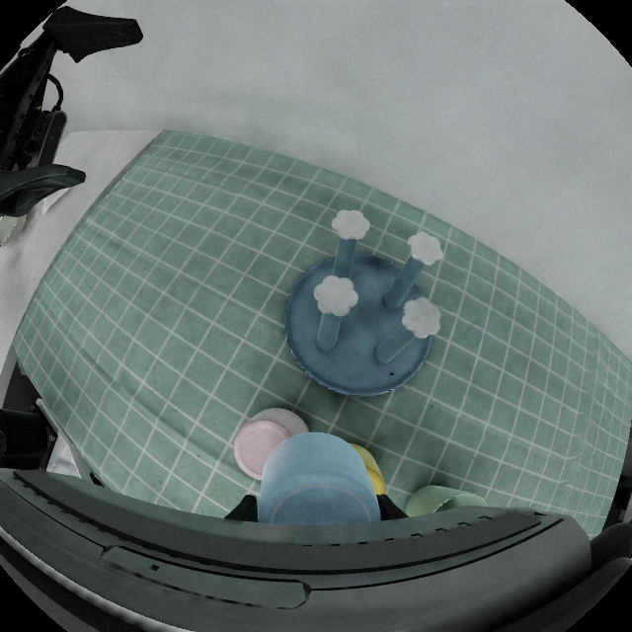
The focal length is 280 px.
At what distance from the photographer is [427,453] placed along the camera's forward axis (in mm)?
282

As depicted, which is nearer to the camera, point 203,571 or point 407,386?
point 203,571

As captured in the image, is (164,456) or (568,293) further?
(568,293)

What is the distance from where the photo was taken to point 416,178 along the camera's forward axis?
0.356 metres

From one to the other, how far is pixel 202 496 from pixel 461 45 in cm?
57.6

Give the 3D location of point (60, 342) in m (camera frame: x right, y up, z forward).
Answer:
(-0.425, -0.044, 0.321)

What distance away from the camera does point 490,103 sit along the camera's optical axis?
0.648ft

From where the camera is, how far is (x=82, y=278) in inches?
14.19

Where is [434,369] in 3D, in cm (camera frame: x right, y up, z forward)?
(14.6, -6.7, 31.8)

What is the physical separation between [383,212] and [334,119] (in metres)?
0.161

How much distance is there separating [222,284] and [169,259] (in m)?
0.104

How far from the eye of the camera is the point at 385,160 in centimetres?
35.6

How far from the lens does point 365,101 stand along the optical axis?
0.280 metres

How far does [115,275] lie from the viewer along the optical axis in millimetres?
362

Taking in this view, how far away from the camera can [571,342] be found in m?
0.328

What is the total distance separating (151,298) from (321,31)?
421 mm

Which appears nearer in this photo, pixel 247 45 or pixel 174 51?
pixel 247 45
